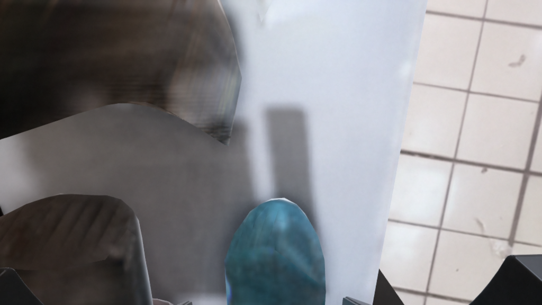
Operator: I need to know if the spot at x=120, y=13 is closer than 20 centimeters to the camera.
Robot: Yes.
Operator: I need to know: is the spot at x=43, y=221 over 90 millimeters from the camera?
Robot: Yes.
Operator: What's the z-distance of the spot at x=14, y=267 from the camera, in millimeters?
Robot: 111 millimeters.
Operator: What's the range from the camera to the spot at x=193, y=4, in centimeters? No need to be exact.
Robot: 14 centimeters.
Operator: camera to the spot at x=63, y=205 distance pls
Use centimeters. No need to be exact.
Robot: 13 centimeters.
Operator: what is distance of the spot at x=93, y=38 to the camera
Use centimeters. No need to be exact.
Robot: 10 centimeters.
